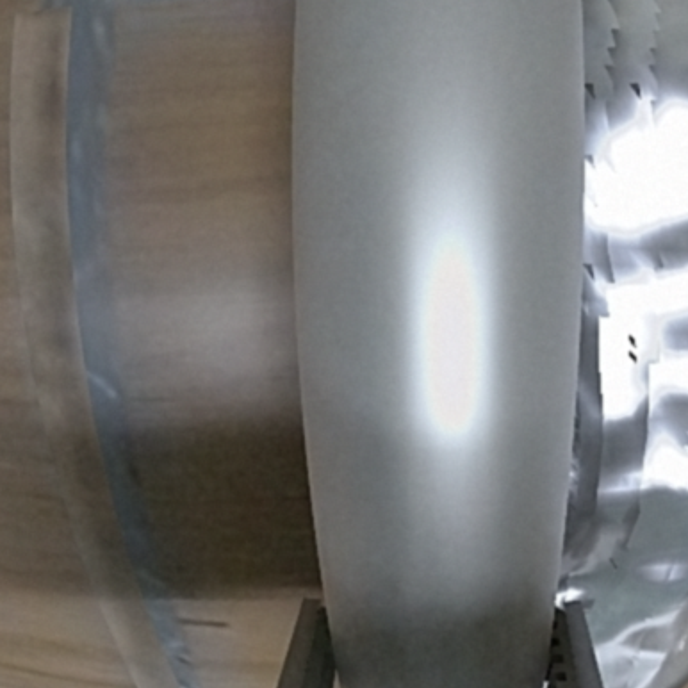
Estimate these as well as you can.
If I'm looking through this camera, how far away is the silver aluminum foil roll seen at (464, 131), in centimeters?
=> approximately 5.6cm
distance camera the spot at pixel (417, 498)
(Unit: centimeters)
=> approximately 6.9cm
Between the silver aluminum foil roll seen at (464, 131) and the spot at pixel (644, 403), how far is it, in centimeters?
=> approximately 8.2cm
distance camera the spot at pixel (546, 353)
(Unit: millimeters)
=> approximately 66mm
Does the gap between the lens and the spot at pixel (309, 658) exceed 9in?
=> no
